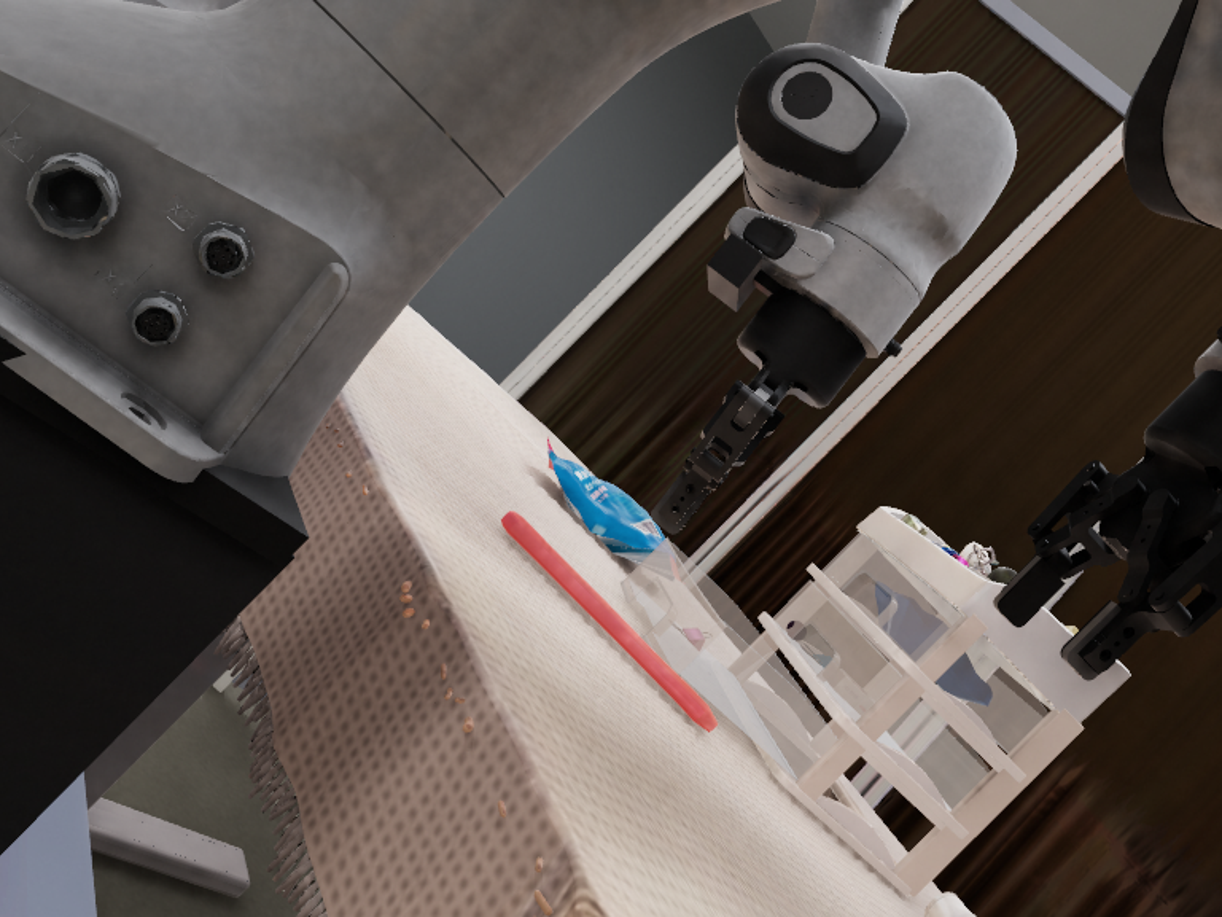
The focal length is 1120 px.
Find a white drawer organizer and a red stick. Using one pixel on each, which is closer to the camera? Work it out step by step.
White drawer organizer: at (904, 608), depth: about 86.1 cm
Red stick: at (646, 658), depth: about 74.3 cm
Depths: 74.3 < 86.1
Closer: red stick
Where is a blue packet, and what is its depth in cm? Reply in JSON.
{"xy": [591, 499], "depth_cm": 108.5}
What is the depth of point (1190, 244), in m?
1.619
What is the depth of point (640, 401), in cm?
187.6
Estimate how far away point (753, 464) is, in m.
1.840
